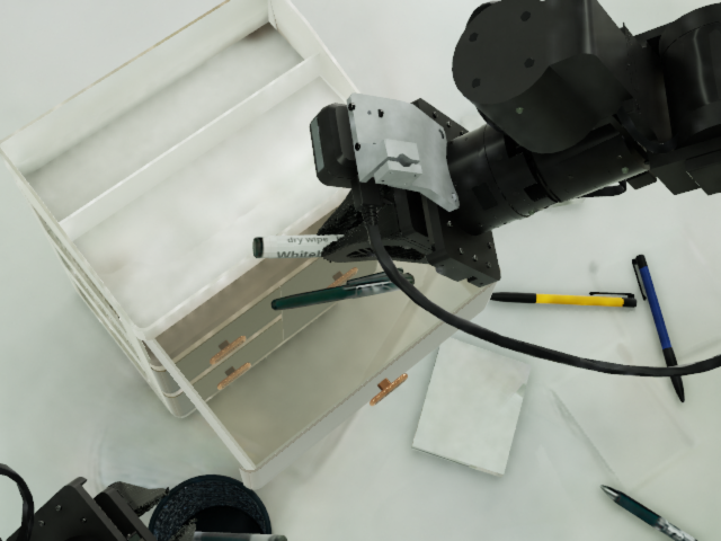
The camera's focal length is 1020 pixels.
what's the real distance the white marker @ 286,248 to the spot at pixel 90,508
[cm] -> 19.1 centimeters
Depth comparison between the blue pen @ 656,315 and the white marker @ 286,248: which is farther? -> The blue pen
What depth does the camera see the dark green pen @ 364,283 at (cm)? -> 73.2 centimeters
